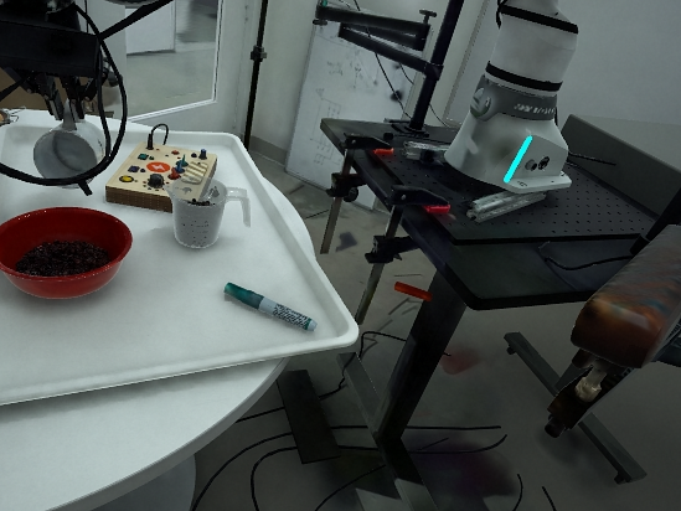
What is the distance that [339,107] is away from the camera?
7.882 feet

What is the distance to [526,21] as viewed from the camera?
0.68 m

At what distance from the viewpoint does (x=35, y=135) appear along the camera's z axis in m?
0.87

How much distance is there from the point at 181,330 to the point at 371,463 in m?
0.93

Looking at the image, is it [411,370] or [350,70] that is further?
[350,70]

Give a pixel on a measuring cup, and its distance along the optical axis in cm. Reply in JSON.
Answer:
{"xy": [186, 222], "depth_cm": 68.4}

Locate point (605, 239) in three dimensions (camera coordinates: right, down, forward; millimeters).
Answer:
(434, -25, 809)

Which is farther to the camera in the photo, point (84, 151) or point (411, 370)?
point (411, 370)

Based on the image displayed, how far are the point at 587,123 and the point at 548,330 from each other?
1176mm

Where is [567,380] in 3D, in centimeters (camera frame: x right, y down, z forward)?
(73.0, 40.3, 158.0)

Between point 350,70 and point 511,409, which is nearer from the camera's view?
point 511,409

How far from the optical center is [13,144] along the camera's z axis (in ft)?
2.75

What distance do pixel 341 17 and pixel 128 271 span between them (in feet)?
2.24

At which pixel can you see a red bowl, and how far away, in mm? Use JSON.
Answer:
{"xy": [103, 226], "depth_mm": 643}

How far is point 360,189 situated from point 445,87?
64.0cm

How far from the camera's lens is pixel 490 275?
0.63 m

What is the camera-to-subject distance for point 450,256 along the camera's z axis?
65.3 centimetres

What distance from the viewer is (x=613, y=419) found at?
5.545 feet

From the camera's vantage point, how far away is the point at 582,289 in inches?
25.94
